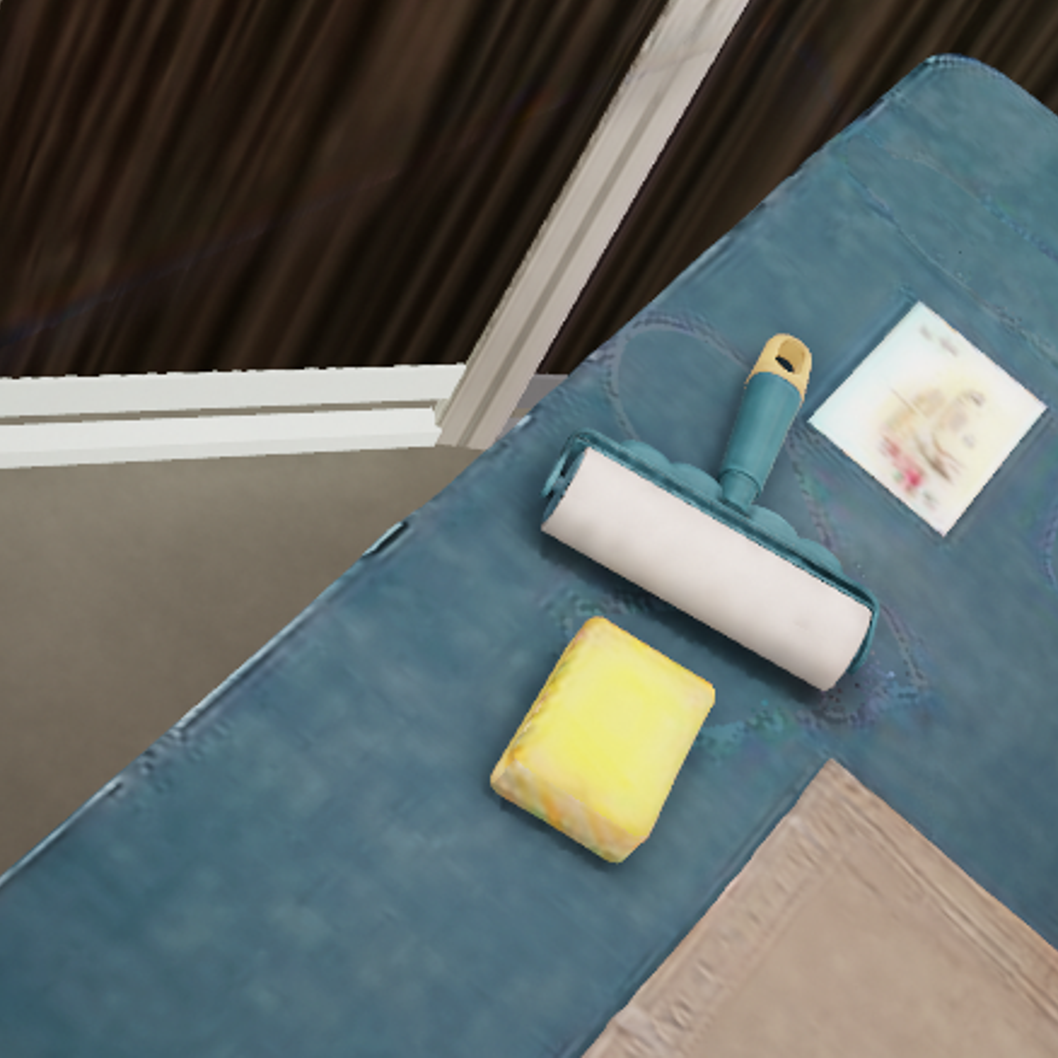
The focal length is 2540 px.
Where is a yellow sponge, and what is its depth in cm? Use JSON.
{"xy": [576, 745], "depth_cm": 111.2}
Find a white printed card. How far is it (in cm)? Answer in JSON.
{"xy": [933, 464], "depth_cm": 137.6}
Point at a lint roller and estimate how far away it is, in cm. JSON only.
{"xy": [766, 580], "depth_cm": 120.4}
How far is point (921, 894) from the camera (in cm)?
118.1
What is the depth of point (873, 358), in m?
1.408
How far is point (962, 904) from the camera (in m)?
1.191
